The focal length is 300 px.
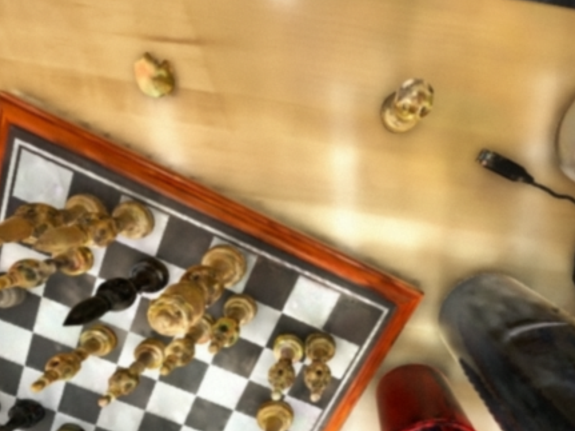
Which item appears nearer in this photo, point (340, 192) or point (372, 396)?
point (340, 192)

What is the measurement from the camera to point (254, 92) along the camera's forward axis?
0.267 m

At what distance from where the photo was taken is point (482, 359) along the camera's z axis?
0.580 ft

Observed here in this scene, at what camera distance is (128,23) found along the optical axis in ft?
0.902

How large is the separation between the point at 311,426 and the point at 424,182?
0.856 feet

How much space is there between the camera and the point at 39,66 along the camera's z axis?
29.1cm

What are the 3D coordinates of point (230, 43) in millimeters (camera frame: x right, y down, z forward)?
(-39, -129, 265)

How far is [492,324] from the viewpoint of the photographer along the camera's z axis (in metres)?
0.185

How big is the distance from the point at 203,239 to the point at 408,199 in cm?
18.0

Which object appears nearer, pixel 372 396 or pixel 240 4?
pixel 240 4

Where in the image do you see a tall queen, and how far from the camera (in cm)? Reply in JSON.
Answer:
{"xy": [203, 288], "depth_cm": 20.4}

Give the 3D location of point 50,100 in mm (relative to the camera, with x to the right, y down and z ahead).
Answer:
(-185, -87, 294)

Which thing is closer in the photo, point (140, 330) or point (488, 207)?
point (488, 207)

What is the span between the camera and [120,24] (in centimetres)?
27.6

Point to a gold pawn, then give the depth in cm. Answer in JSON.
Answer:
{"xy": [67, 363], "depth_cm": 25.1}

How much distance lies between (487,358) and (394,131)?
0.182 metres

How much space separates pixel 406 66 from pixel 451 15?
0.046 metres

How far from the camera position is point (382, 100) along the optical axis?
25.1cm

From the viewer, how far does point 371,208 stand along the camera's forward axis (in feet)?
0.863
